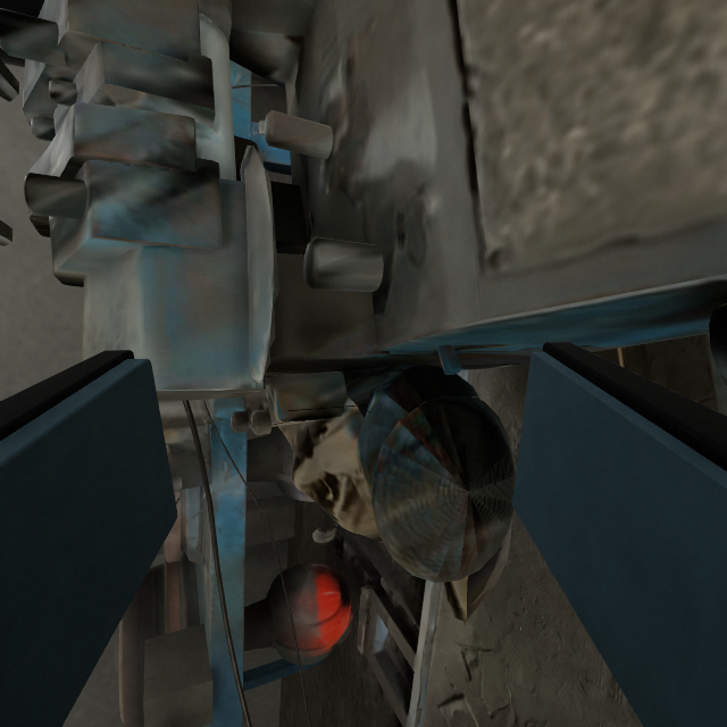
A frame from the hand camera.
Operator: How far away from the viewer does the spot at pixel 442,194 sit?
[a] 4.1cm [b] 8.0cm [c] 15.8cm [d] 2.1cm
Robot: [c]
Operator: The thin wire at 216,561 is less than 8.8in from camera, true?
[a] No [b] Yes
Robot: [a]
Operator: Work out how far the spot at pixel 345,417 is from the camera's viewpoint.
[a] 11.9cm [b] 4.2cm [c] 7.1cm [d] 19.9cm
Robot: [d]
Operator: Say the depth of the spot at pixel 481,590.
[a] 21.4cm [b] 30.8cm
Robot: [a]
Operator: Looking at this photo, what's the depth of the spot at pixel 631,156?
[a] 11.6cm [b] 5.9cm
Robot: [a]
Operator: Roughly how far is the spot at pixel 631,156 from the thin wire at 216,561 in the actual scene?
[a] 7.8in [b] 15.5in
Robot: [b]
